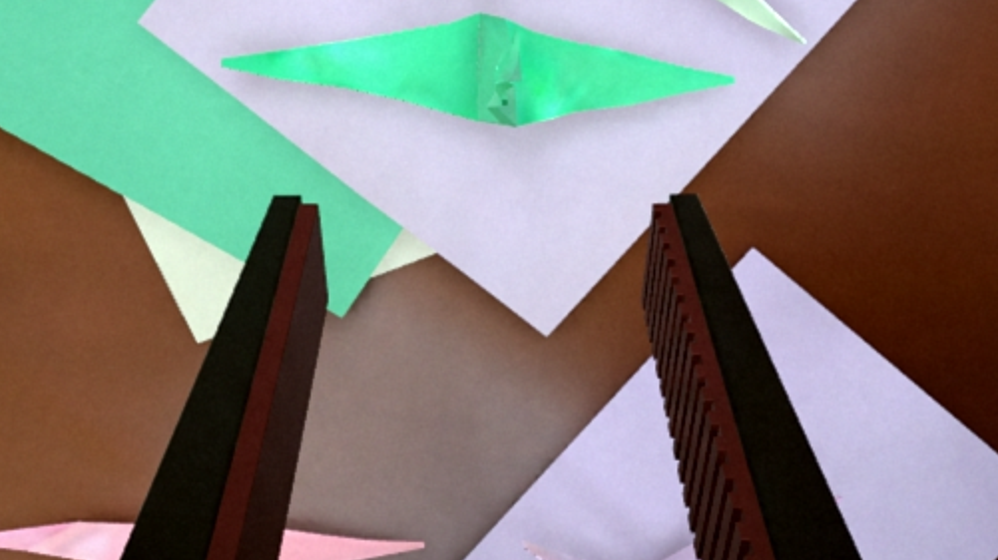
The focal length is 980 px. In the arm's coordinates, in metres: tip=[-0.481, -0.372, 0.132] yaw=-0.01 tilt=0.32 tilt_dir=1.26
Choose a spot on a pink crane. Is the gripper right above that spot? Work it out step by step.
Pink crane: at (108, 547)
Spot straight below the gripper: (445, 116)
Error right in the picture ≈ -0.103 m
Error up in the picture ≈ -0.130 m
Picture right, in the arm's axes = (cos(yaw), sin(yaw)) = (cos(-0.01), sin(-0.01)) = (1.000, -0.010)
Picture up, in the arm's axes = (-sin(yaw), cos(yaw)) = (0.010, 1.000)
Move = error right · picture right + error up · picture up = -0.103 · (1.000, -0.010) + (-0.130) · (0.010, 1.000) = (-0.104, -0.129) m
Goal = tip + move = (-0.481, -0.372) + (-0.104, -0.129) = (-0.585, -0.501) m
Distance to move = √((-0.104)² + (-0.129)²) = 0.166 m
Lined up (within 0.02 m)? 0.166 ≥ 0.02, so no
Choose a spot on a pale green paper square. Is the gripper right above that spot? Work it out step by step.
Pale green paper square: at (192, 260)
Spot straight below the gripper: (445, 116)
Error right in the picture ≈ -0.072 m
Error up in the picture ≈ -0.041 m
Picture right, in the arm's axes = (cos(yaw), sin(yaw)) = (cos(-0.01), sin(-0.01)) = (1.000, -0.010)
Picture up, in the arm's axes = (-sin(yaw), cos(yaw)) = (0.010, 1.000)
Move = error right · picture right + error up · picture up = -0.072 · (1.000, -0.010) + (-0.041) · (0.010, 1.000) = (-0.072, -0.040) m
Goal = tip + move = (-0.481, -0.372) + (-0.072, -0.040) = (-0.553, -0.412) m
Distance to move = √((-0.072)² + (-0.040)²) = 0.082 m
Lined up (within 0.02 m)? 0.082 ≥ 0.02, so no
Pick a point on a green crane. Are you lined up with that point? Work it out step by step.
Green crane: at (423, 66)
Spot straight below the gripper: (445, 116)
Error right in the picture ≈ -0.006 m
Error up in the picture ≈ 0.015 m
Picture right, in the arm's axes = (cos(yaw), sin(yaw)) = (cos(-0.01), sin(-0.01)) = (1.000, -0.010)
Picture up, in the arm's axes = (-sin(yaw), cos(yaw)) = (0.010, 1.000)
Move = error right · picture right + error up · picture up = -0.006 · (1.000, -0.010) + 0.015 · (0.010, 1.000) = (-0.006, 0.015) m
Goal = tip + move = (-0.481, -0.372) + (-0.006, 0.015) = (-0.487, -0.357) m
Distance to move = √((-0.006)² + 0.015²) = 0.016 m
Lined up (within 0.02 m)? 0.016 < 0.02, so yes
